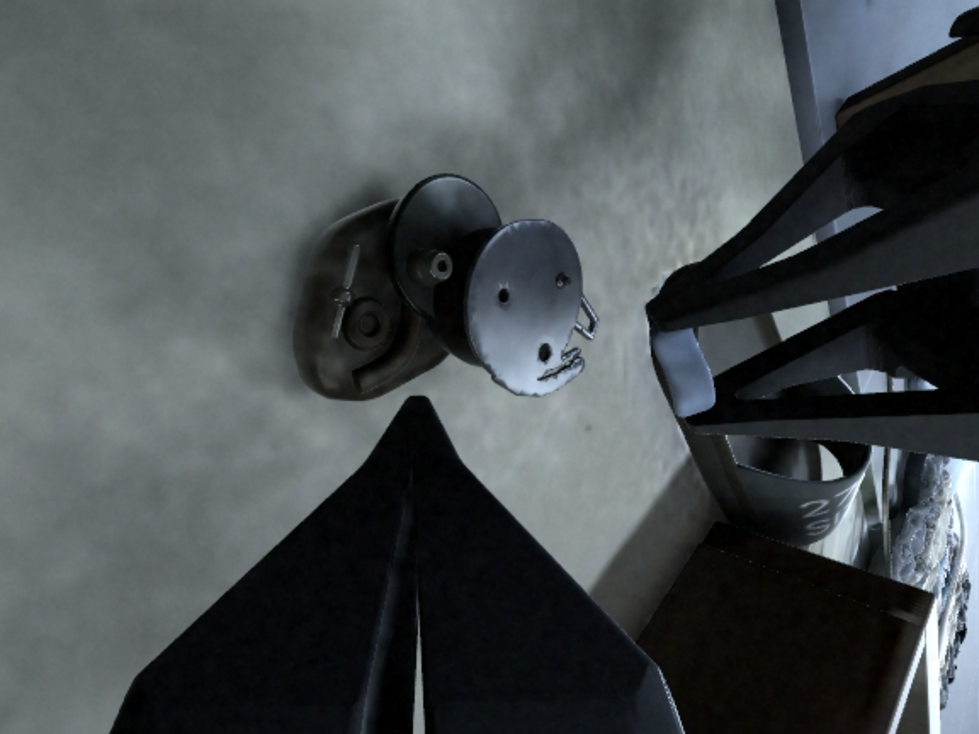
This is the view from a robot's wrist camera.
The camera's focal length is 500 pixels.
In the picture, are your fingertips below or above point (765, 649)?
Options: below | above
above
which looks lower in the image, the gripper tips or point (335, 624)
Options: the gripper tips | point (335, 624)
point (335, 624)
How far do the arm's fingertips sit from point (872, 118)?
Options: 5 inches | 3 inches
5 inches
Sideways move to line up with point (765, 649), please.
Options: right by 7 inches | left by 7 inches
right by 7 inches
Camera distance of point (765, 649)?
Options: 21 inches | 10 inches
10 inches
